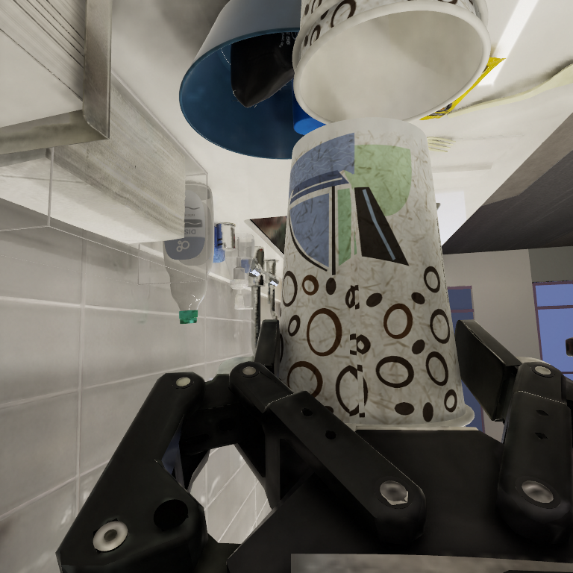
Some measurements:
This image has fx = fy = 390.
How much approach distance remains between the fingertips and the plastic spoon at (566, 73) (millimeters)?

Looks like 278 mm.

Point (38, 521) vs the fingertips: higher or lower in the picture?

Point (38, 521) is lower in the picture.

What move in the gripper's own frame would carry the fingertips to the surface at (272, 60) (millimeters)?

Go 45 mm to the left, 139 mm up and 167 mm forward.

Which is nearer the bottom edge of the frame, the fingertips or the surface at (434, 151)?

The fingertips are closer to the bottom edge than the surface at (434, 151).

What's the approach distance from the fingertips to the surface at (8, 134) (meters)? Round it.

Estimated 0.14 m.

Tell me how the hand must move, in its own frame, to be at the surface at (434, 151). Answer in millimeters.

In the gripper's frame, the offset from the fingertips to the surface at (434, 151) is 165 mm to the right, 78 mm up and 408 mm forward.

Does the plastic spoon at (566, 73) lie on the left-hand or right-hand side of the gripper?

It's right for the plastic spoon at (566, 73).

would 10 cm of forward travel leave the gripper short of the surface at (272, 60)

Yes.

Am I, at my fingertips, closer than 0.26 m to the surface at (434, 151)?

No.

